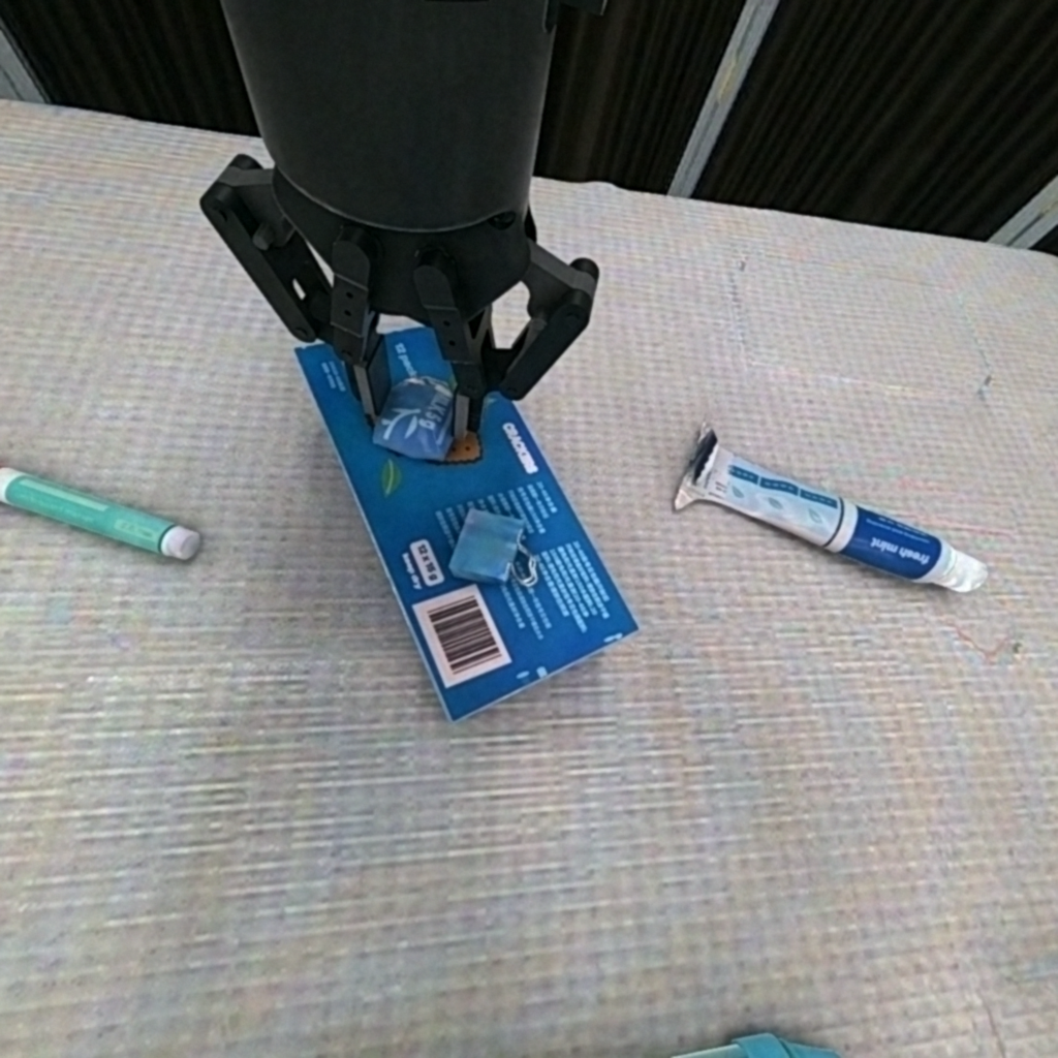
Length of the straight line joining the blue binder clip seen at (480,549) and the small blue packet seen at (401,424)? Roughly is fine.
My estimate is 8 centimetres.
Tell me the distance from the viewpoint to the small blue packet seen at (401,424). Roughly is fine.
It's about 24 centimetres away.
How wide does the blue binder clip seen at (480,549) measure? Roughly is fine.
Roughly 4 centimetres.
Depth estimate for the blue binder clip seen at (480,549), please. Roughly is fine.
Estimated at 22 centimetres.
